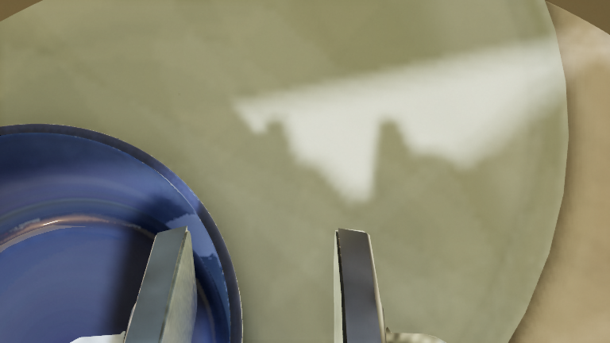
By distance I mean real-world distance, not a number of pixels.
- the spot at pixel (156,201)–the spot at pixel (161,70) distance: 6.6 cm
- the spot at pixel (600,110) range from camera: 24.6 cm
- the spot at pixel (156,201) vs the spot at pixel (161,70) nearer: the spot at pixel (156,201)
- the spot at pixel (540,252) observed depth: 21.7 cm
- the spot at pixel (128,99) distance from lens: 24.0 cm
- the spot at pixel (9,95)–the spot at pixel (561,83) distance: 19.0 cm
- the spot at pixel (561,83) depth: 24.0 cm
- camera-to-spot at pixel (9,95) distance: 24.0 cm
